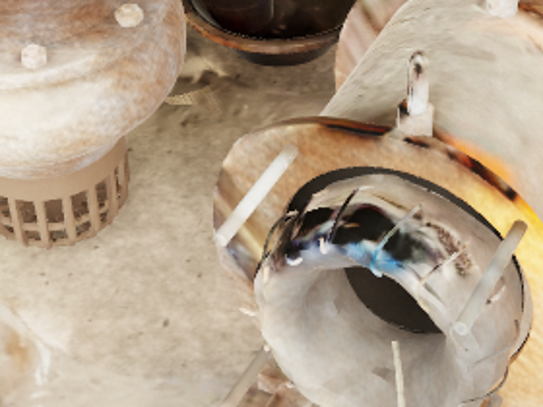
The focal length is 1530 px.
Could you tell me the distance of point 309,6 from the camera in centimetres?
165.5

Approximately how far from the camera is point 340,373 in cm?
112.7

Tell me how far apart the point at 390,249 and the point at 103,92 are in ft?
1.015

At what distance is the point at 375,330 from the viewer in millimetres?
1152

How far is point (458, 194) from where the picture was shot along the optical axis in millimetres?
1039

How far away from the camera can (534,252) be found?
104.0cm

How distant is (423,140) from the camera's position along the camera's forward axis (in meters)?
1.033

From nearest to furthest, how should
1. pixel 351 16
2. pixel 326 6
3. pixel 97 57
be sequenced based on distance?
1. pixel 97 57
2. pixel 351 16
3. pixel 326 6

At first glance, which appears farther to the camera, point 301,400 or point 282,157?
point 301,400

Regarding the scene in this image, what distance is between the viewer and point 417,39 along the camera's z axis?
3.770 feet

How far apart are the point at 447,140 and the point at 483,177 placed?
0.045 meters

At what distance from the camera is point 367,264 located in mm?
1017

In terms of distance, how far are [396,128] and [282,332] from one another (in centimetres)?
17.4

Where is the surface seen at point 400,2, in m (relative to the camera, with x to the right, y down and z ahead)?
(0.105, -0.163, 1.245)

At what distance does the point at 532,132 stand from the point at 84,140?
0.358 metres

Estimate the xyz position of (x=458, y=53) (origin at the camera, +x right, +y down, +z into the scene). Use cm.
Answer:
(13.7, -11.0, 112.4)

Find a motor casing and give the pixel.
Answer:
(396, 216)

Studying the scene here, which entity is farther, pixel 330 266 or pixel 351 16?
pixel 351 16
